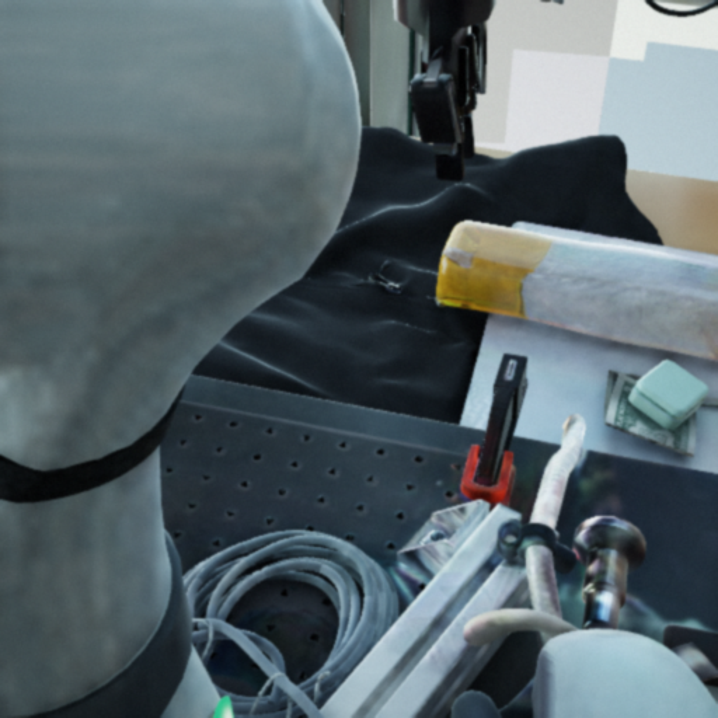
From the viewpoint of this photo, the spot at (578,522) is 72.4 cm away.
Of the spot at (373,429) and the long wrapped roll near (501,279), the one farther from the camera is the long wrapped roll near (501,279).
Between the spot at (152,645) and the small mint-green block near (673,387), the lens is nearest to the spot at (152,645).
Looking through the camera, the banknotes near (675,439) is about 85.9 cm away.
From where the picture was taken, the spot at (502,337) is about 95.8 cm away.
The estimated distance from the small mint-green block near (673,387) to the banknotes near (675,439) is 4.0 cm.
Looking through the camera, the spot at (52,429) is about 32.1 cm away.
